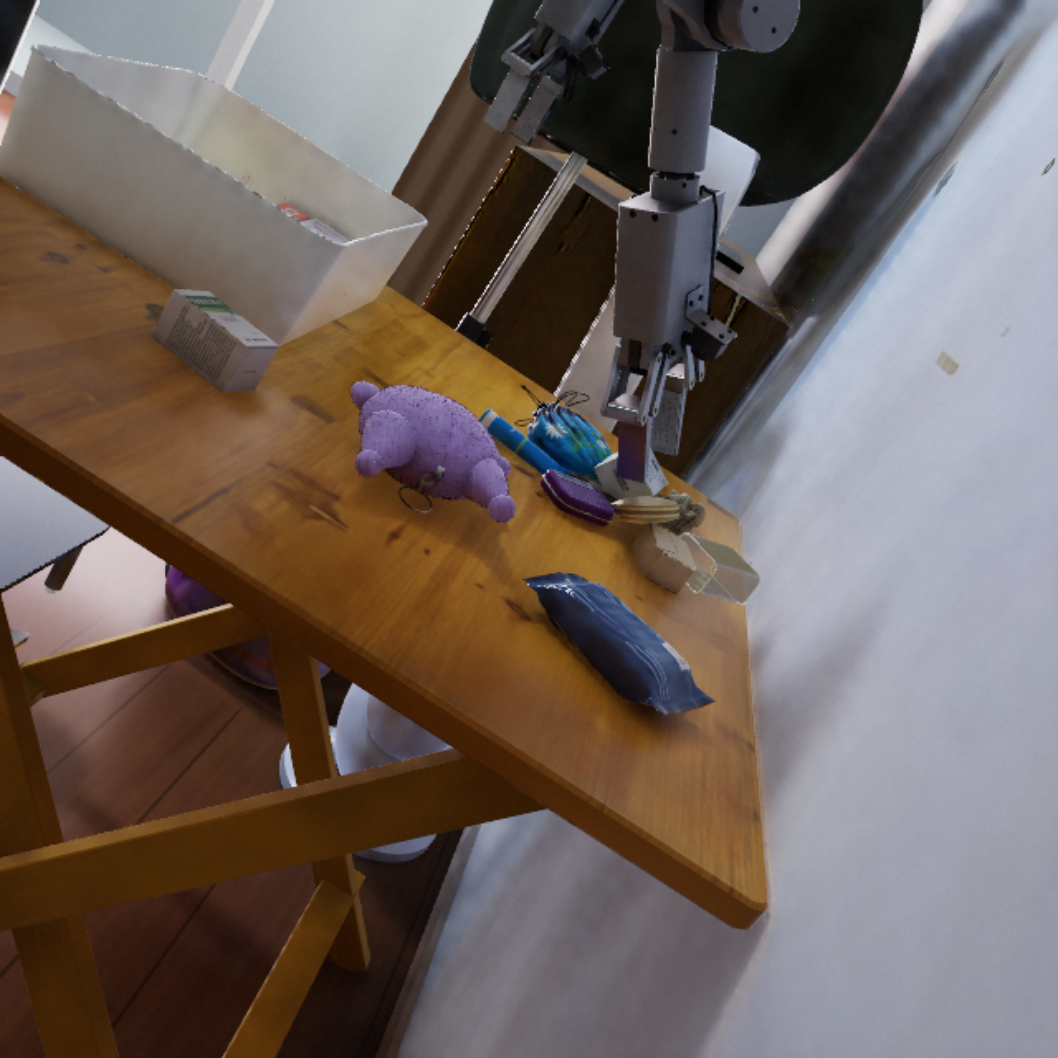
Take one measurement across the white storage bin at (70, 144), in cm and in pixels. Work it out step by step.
Actual size ~ 31.7 cm
Edge pixels: (23, 74), (374, 299)
Size in pixels = sqrt((374 - 23)**2 + (299 - 74)**2) = 417 px
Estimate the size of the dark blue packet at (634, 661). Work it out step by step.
Actual size ~ 11.6 cm
Edge pixels: (547, 573), (685, 712)
Size in pixels = sqrt((685 - 547)**2 + (712 - 573)**2) = 196 px
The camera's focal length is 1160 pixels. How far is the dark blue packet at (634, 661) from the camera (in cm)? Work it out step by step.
Depth = focal length * actual size / size in pixels = 1160 * 11.6 / 196 = 68.7 cm
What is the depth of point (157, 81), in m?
0.949
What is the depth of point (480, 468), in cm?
70.9
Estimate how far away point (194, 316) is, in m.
0.688
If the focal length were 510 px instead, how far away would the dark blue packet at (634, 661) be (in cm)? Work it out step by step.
Depth = focal length * actual size / size in pixels = 510 * 11.6 / 196 = 30.2 cm
